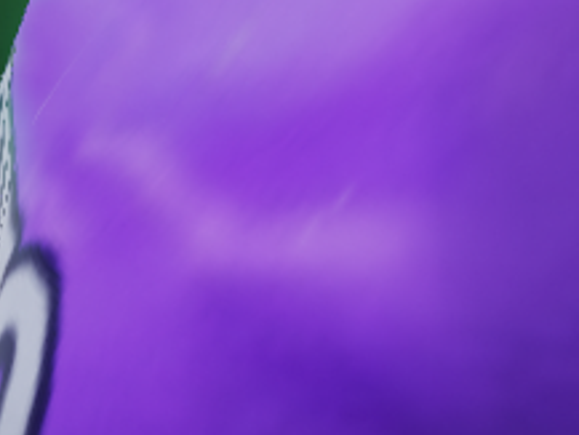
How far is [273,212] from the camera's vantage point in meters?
0.06

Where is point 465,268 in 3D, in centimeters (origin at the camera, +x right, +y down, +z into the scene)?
(0.7, 0.2, 5.2)

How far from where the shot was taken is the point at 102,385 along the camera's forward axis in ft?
0.25

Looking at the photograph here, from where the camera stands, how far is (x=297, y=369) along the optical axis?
61 mm

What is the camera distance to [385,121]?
0.191ft

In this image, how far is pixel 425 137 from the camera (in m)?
0.06

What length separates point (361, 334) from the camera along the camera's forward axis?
0.06 m

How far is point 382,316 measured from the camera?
0.184ft

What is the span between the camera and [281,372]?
62 mm

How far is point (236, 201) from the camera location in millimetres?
68
